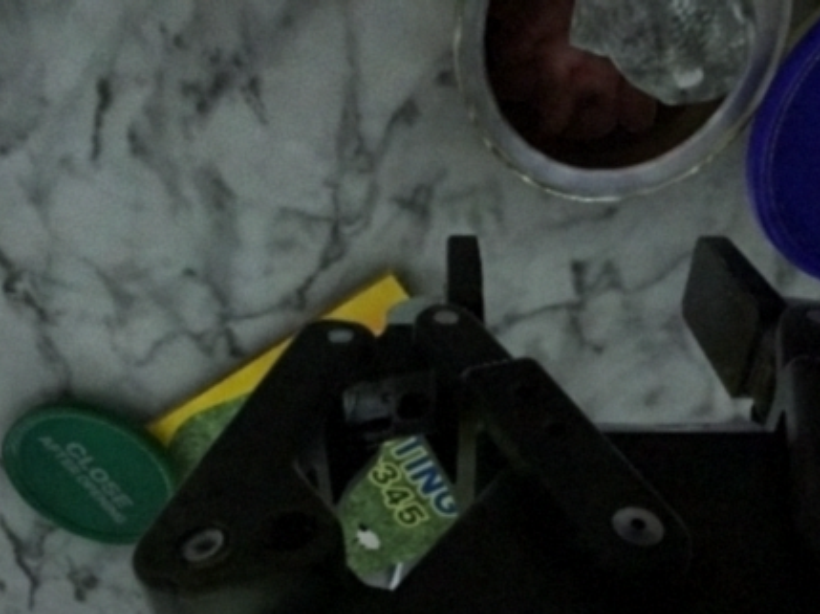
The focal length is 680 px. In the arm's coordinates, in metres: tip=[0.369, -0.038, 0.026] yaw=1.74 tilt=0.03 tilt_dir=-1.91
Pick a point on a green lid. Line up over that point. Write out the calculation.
Green lid: at (73, 467)
Going straight down, the gripper lands at: (541, 153)
Offset right in the image: about -0.212 m
Offset up in the image: about -0.149 m
Image right, in the arm's axes = (cos(yaw), sin(yaw)) = (cos(1.74), sin(1.74)) = (-0.168, 0.986)
Image up, in the arm's axes = (-sin(yaw), cos(yaw)) = (-0.986, -0.168)
Move = offset right * image right + offset up * image up = -0.212 * (-0.168, 0.986) + (-0.149) * (-0.986, -0.168) = (0.183, -0.184) m
Goal = tip + move = (0.369, -0.038) + (0.183, -0.184) = (0.552, -0.222) m
Length of the move = sqrt(0.183^2 + (-0.184)^2) = 0.260 m
Lined up to begin with (within 0.02 m)? 0.260 >= 0.02, so no
